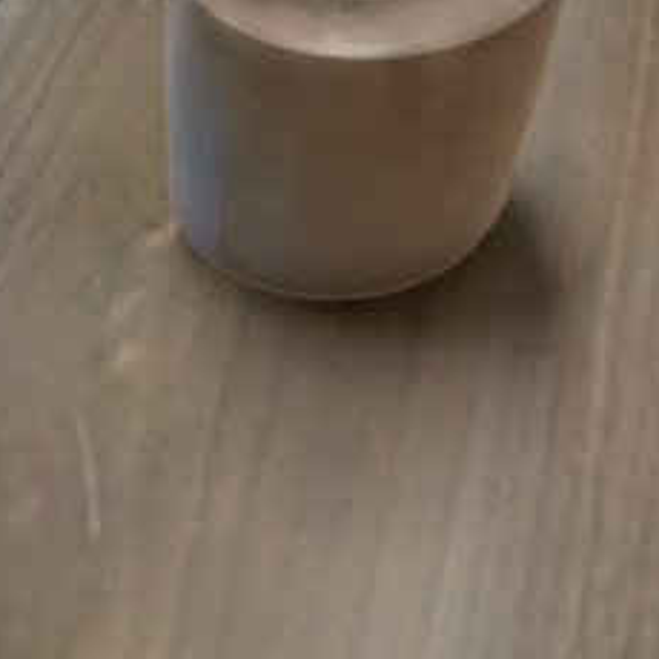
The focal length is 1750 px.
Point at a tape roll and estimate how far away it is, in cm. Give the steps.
Position in the image: (330, 144)
Endpoints: (166, 65), (546, 65)
Apparent size = 546 − 166 = 380 px
Physical size ≈ 5.4 cm
Distance = focal length × physical size ÷ apparent size = 1750 × 5.4 ÷ 380 = 24.9 cm
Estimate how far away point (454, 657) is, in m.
0.23
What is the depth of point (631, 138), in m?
0.30
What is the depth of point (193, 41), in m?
0.24
